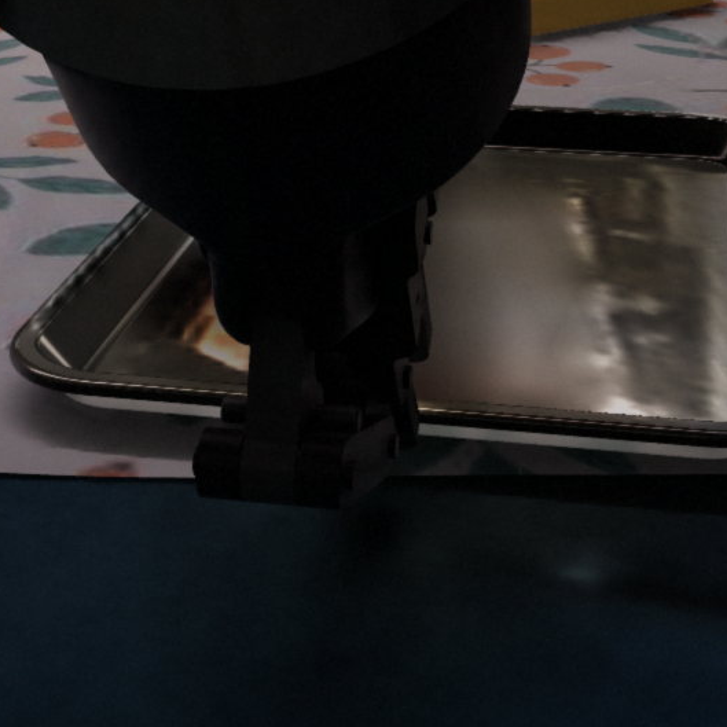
point (x=483, y=698) z distance from camera: 11.6 inches
point (x=401, y=180) z distance from camera: 8.8 inches
point (x=447, y=287) z distance from camera: 18.4 inches
point (x=173, y=336) z distance from camera: 17.2 inches
